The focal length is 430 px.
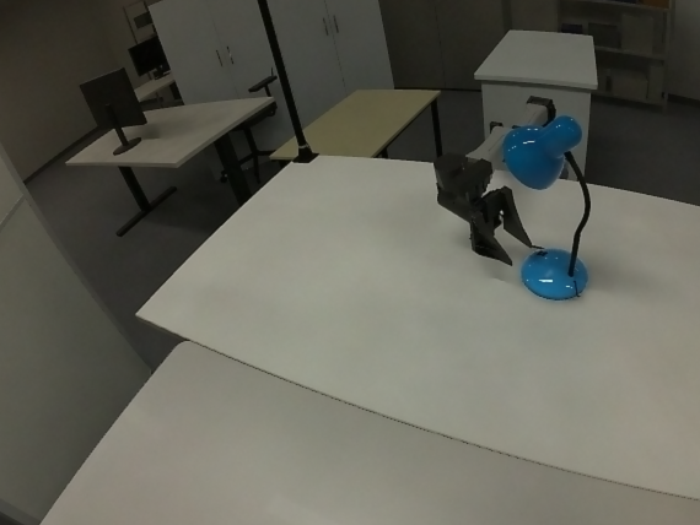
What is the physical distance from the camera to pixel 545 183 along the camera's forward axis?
0.641m

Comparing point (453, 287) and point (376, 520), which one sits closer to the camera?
point (376, 520)

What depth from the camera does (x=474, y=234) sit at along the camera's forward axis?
2.554 ft

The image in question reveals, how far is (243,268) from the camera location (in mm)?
1042

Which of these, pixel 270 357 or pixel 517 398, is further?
pixel 270 357

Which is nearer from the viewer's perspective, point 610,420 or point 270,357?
point 610,420

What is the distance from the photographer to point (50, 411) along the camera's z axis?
39.41 inches

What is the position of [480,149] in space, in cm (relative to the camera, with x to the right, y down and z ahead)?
(29.6, -26.1, 92.1)

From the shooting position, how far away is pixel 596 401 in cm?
58.3

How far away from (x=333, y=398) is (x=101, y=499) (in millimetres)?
491

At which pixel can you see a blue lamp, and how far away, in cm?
[553,270], 76.9 cm

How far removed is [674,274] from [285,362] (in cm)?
83.6

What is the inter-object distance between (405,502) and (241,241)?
81.2 centimetres

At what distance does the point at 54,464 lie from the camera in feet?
3.026

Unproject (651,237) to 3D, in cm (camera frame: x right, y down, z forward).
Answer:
(70.1, -7.0, 82.7)

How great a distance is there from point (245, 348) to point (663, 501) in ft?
2.612

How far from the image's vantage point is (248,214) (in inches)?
48.86

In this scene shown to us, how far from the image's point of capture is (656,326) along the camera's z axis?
65.2 cm
